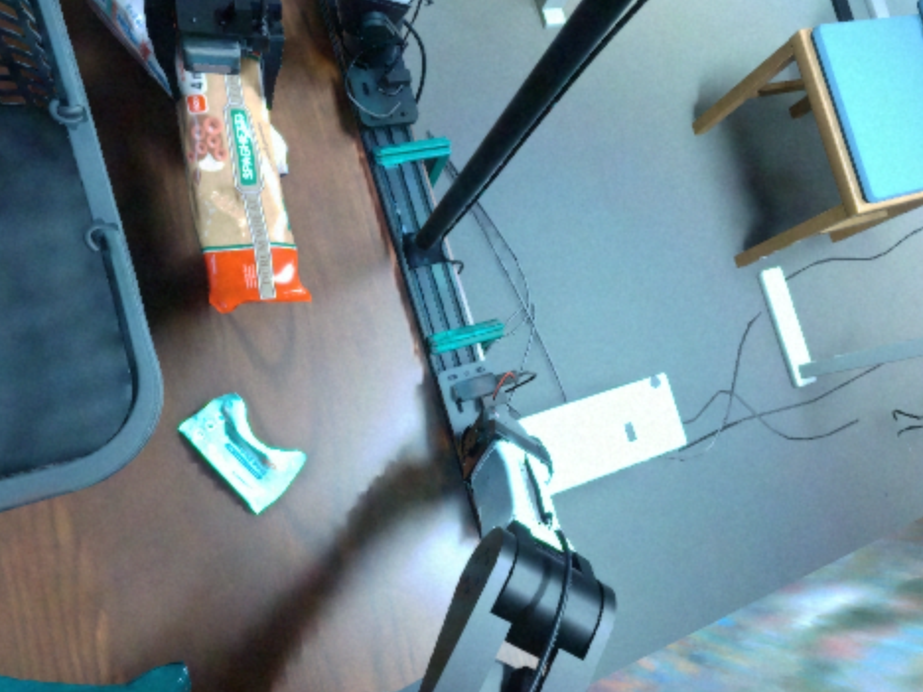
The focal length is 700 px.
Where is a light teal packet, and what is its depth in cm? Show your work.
Position in the image: (210, 434)
Edge pixels: (207, 404), (285, 488)
Span in pixels = sqrt((285 - 207)^2 + (488 - 404)^2) = 115 px
Actual span: about 12.0 cm
Depth = focal length * actual span / span in pixels = 700 * 12.0 / 115 = 73.0 cm
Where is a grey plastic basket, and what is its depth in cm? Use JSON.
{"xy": [18, 174], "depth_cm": 70.1}
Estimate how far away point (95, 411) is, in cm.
69.8
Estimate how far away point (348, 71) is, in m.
0.791
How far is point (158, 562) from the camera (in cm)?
72.4
